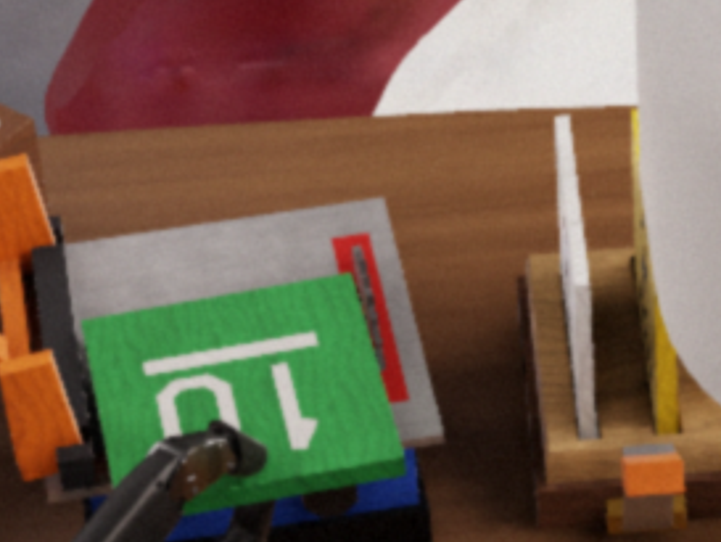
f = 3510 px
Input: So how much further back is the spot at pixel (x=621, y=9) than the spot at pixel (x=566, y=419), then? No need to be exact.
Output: How much farther the spot at pixel (x=621, y=9) is than the spot at pixel (x=566, y=419) from the camera: 106 centimeters.
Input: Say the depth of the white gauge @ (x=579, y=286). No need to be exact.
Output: The estimated depth of the white gauge @ (x=579, y=286) from the camera is 139 centimeters.
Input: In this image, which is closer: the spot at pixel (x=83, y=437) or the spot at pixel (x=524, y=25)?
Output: Looking at the spot at pixel (x=83, y=437) and the spot at pixel (x=524, y=25), the camera sits closer to the spot at pixel (x=83, y=437).
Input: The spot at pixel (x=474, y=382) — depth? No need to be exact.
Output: In this image, the depth of the spot at pixel (x=474, y=382) is roughly 152 centimeters.
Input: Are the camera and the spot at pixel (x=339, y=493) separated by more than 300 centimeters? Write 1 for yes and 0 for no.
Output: 0
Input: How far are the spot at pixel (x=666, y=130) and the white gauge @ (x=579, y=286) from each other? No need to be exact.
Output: A string stretched from the spot at pixel (x=666, y=130) to the white gauge @ (x=579, y=286) would measure 57 centimeters.
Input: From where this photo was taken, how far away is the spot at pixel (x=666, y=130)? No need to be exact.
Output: From where the picture was taken, the spot at pixel (x=666, y=130) is about 82 centimeters away.
